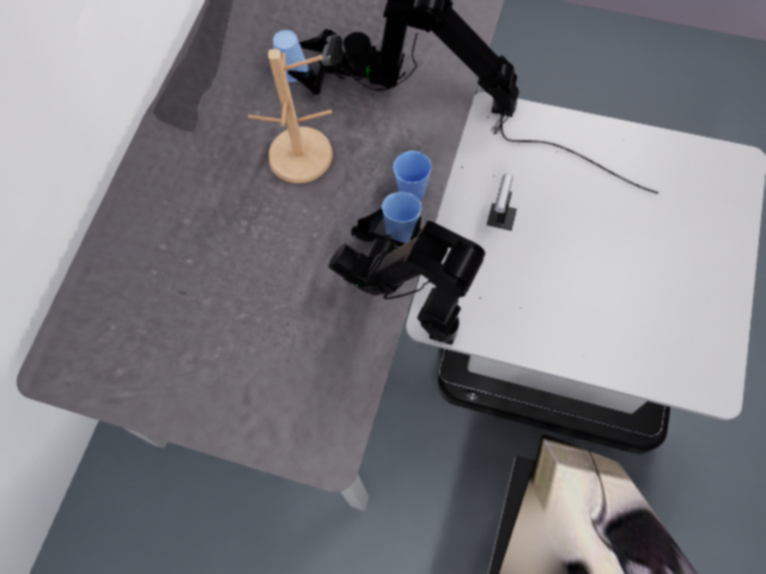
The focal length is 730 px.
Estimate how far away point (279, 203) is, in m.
1.73
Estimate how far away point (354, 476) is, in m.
1.47
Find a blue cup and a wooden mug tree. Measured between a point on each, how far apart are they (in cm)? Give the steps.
Blue cup: pixel (419, 165), depth ~ 167.3 cm
Wooden mug tree: pixel (305, 157), depth ~ 175.7 cm
Difference across the image ~ 27.3 cm
Depth difference = 175.7 - 167.3 = 8.4 cm
Distance = sqrt(difference across the image**2 + depth difference**2) = sqrt(27.3**2 + 8.4**2) = 28.6 cm
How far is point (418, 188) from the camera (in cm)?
163.8
